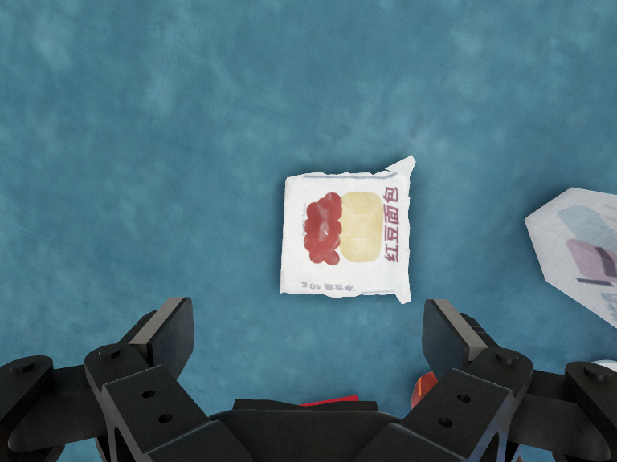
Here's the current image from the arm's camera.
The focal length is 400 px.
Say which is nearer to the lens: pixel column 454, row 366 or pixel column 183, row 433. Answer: pixel column 183, row 433
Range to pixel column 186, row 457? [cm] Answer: 5.9
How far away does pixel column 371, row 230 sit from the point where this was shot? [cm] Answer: 27.5
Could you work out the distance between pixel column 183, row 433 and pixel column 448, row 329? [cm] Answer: 8.3
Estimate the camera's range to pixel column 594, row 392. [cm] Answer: 8.8
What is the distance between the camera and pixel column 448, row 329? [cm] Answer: 12.0
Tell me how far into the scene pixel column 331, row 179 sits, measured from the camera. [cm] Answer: 27.6
